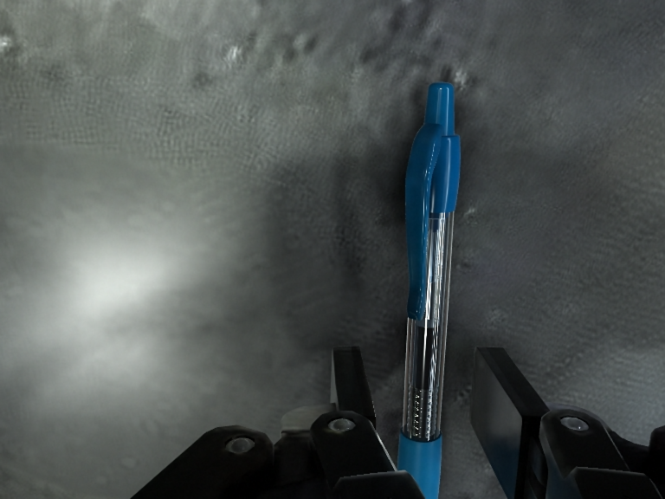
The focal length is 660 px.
1. camera to pixel (201, 162) distance pls
Answer in a sentence.
It's 6.2 in away.
2. How far away from the viewer does the blue pen @ (429, 224) sit? Tell me briefly.
Estimated at 6.0 in.
3. depth from camera for pixel (519, 104)
Tell me briefly.
Roughly 6.2 in from the viewpoint.
4. Distance of pixel (48, 266) from the lens? Answer in a sentence.
I'd say 6.4 in.
5. Is pixel (521, 116) less than 10 in out from the lens?
yes
6. What's the z-distance of pixel (34, 4) from the camera? Answer in a sentence.
The camera is 5.7 in from pixel (34, 4).
